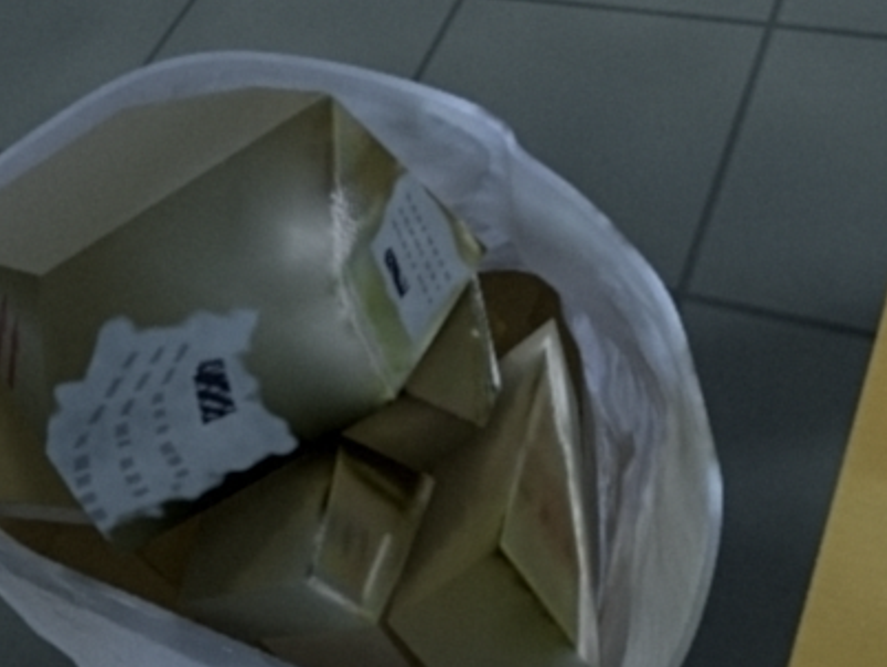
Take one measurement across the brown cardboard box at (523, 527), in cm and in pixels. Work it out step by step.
Real size ≈ 11.4 cm
Endpoints: (415, 537), (586, 522)
Size in pixels = √((586 − 415)² + (537 − 522)²) = 172 px
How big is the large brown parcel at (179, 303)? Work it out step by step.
Real size ≈ 28.7 cm
Endpoints: (16, 404), (404, 165)
Size in pixels = √((404 − 16)² + (404 − 165)²) = 456 px
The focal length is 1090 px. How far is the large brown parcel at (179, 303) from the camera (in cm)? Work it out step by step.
Depth = focal length × real size / size in pixels = 1090 × 28.7 / 456 = 68.6 cm
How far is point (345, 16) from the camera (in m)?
2.206
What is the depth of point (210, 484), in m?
0.671
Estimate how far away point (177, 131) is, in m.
0.707
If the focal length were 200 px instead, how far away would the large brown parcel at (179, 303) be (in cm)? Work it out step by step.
Depth = focal length × real size / size in pixels = 200 × 28.7 / 456 = 12.6 cm
